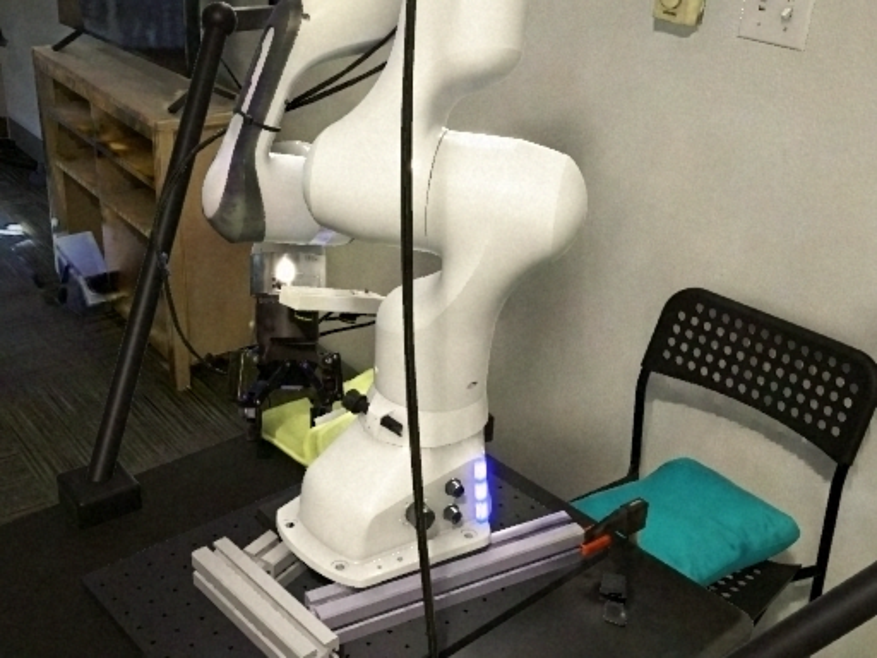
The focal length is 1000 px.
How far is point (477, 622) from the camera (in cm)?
95.3
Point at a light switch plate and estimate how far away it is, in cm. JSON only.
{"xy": [790, 29], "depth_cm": 146.0}
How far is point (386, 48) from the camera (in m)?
2.228
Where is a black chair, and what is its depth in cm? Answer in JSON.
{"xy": [757, 593], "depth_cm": 147.6}
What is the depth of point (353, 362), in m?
2.671
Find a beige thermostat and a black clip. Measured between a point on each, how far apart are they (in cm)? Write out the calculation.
Beige thermostat: pixel (694, 7), depth ≈ 155.1 cm
Black clip: pixel (610, 585), depth ≈ 101.8 cm
Difference across the image ≈ 78.8 cm
Depth difference = 155.1 - 101.8 = 53.3 cm
Distance = √(difference across the image² + depth difference²) = √(78.8² + 53.3²) = 95.1 cm
